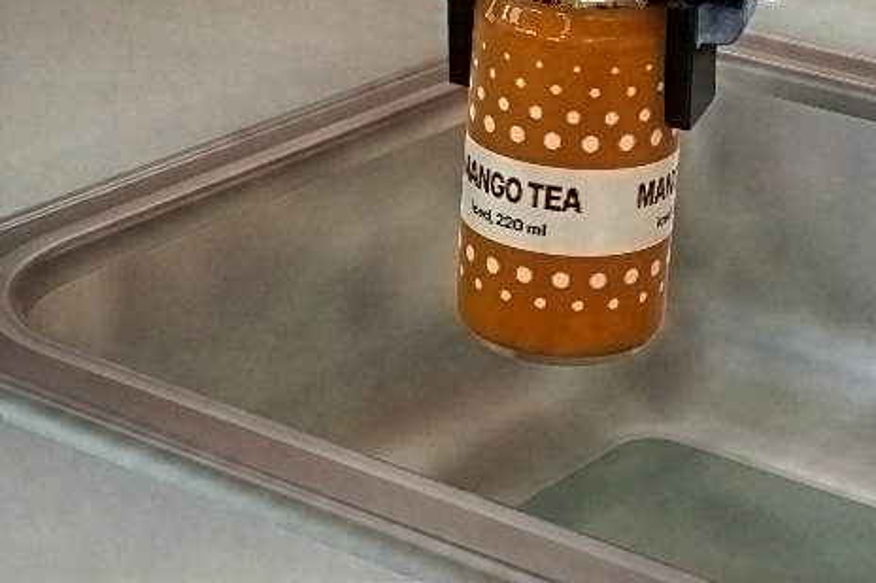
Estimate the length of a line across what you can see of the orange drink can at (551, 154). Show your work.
True size ≈ 5.7 cm
Edge pixels: (464, 149), (677, 163)
Size in pixels = √((677 − 464)² + (163 − 149)²) = 213 px
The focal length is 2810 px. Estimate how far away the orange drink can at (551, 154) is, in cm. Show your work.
Distance from the camera = focal length × true size ÷ size in pixels = 2810 × 5.7 ÷ 213 = 75.2 cm
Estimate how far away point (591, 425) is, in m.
0.907
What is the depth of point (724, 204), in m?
0.926
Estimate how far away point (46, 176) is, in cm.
80.1
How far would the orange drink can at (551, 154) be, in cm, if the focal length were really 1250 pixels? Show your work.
Distance from the camera = focal length × true size ÷ size in pixels = 1250 × 5.7 ÷ 213 = 33.5 cm
